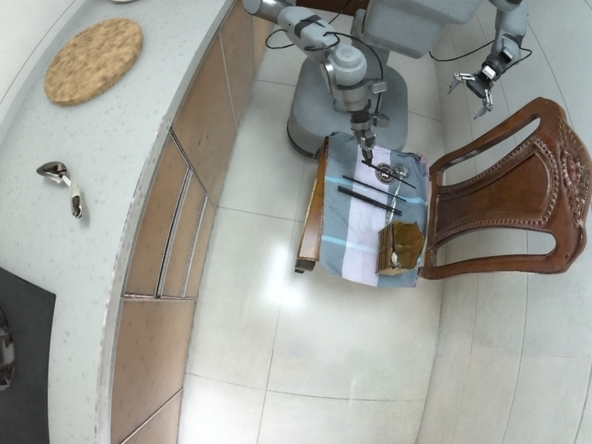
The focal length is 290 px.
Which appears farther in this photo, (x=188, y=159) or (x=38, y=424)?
(x=188, y=159)

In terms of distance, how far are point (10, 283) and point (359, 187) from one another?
1.069 metres

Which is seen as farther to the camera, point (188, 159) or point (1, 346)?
point (188, 159)

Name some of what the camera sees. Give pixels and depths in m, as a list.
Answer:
- round board (80, 83): 0.557 m
- metal utensil (57, 172): 0.485 m

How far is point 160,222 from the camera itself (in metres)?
0.719

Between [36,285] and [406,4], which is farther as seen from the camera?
[406,4]

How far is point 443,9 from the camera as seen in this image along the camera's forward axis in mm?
510

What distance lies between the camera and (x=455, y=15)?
0.513 metres

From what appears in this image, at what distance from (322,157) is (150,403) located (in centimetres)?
101.0

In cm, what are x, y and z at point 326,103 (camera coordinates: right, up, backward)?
(14.0, 53.7, -125.3)

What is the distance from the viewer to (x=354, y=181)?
3.204ft

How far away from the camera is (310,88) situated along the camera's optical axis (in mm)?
1271

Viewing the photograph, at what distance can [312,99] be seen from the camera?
4.113 feet

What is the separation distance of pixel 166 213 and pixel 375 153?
29.13 inches

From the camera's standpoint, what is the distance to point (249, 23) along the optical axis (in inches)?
42.78

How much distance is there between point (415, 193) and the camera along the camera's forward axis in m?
1.000

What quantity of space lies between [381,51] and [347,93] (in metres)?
0.635

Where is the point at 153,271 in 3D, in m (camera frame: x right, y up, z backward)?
(-0.380, -0.134, -0.713)
